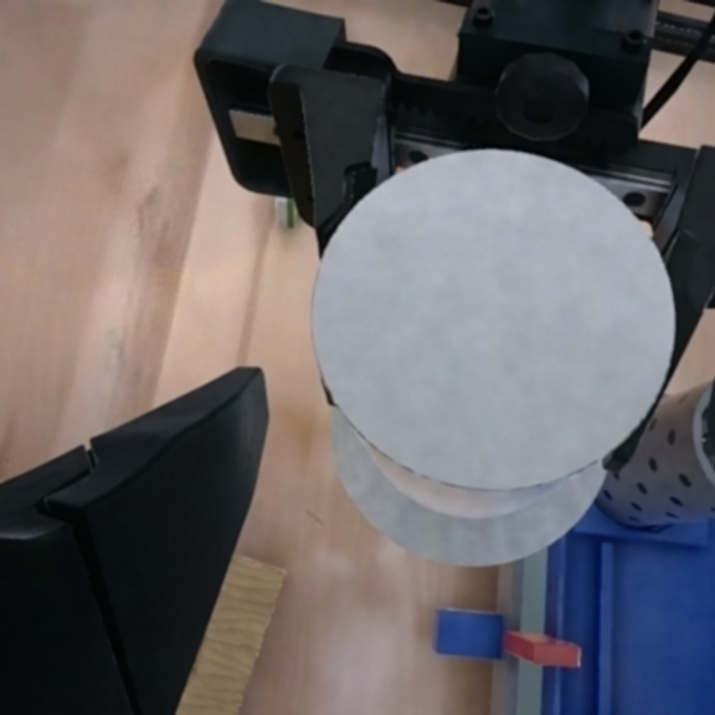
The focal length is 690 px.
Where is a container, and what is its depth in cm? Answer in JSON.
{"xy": [512, 283], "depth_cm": 11.1}
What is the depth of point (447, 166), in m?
0.117
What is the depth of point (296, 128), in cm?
17.6
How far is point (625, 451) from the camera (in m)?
0.145
